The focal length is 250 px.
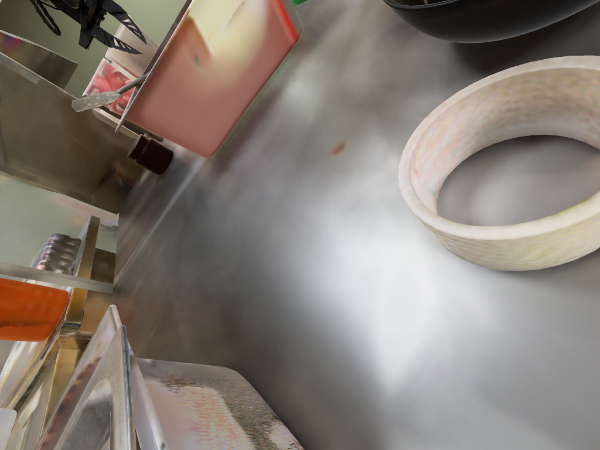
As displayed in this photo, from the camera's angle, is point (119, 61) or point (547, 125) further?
point (119, 61)

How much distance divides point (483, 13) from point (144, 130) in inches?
39.64

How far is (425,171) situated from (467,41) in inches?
3.71

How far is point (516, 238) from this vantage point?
0.095 m

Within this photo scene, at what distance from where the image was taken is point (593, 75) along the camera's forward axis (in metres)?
0.101

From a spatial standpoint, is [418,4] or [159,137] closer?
[418,4]

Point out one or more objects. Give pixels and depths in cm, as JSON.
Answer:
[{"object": "tape roll", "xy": [475, 111], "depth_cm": 13.9}, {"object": "metal utensil", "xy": [85, 105], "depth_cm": 68.7}, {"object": "brown jar", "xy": [143, 154], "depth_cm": 67.2}, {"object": "red bin", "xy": [221, 72], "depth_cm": 40.9}, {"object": "pan lid", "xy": [94, 428], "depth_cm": 14.1}]

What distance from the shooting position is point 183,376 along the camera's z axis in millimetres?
169

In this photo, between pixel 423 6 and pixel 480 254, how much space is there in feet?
0.464

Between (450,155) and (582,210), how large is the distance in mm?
85

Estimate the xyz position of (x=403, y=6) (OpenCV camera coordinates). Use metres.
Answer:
(0.064, -0.136, 0.156)

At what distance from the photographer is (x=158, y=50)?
2.358 ft

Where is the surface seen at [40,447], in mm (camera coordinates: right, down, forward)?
(-195, 167, 189)

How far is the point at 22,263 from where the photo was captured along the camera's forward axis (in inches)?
57.32

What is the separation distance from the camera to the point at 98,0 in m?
0.523

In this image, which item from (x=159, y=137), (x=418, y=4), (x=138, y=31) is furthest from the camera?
(x=159, y=137)

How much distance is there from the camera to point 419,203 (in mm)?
125

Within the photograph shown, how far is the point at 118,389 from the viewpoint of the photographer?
117mm
